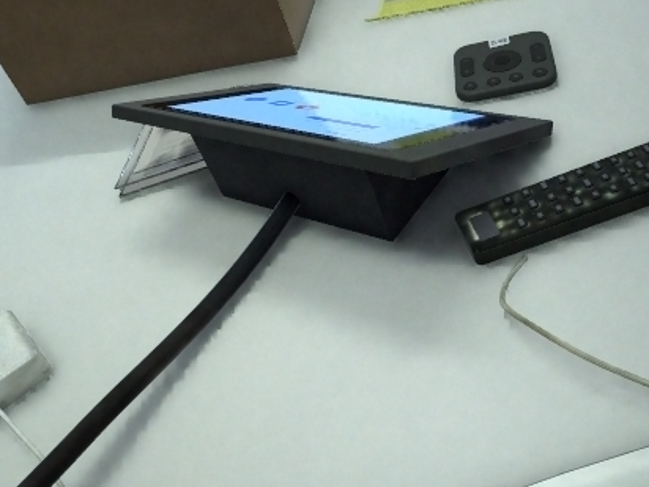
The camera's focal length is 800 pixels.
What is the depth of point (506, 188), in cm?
59.7
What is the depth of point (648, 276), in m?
0.495
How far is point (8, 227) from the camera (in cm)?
79.7
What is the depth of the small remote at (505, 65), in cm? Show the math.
Physical span ≈ 8.5 cm
Edges: (453, 76), (553, 56)
Span in pixels = √((553 − 453)² + (76 − 56)²) = 102 px
Depth = focal length × physical span / span in pixels = 800 × 8.5 / 102 = 66.7 cm
